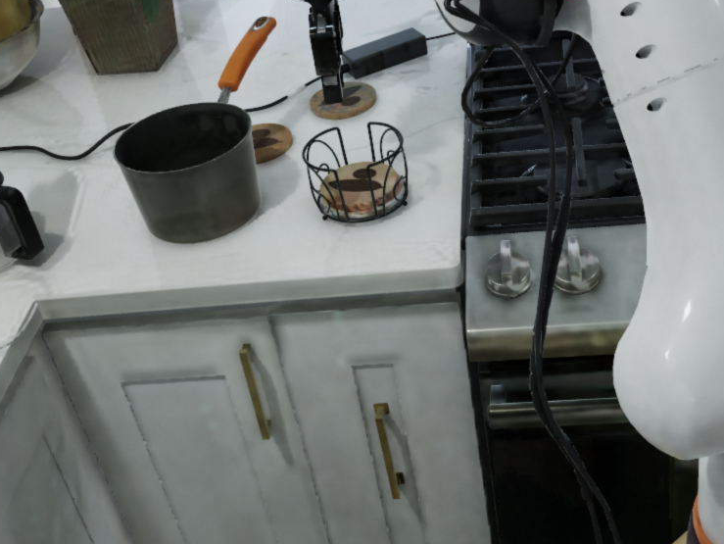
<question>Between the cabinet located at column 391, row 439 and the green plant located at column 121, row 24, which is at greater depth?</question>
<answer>The green plant is more distant.</answer>
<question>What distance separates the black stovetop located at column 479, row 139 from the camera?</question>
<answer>Close to 137 centimeters.</answer>
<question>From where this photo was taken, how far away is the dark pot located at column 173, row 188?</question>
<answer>I'd estimate 127 centimeters.</answer>
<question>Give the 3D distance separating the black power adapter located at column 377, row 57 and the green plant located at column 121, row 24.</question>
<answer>42 centimeters or so.</answer>
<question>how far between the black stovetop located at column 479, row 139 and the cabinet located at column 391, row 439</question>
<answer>~41 centimeters</answer>
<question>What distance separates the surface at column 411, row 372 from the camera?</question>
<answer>The surface at column 411, row 372 sits about 132 centimeters away.</answer>
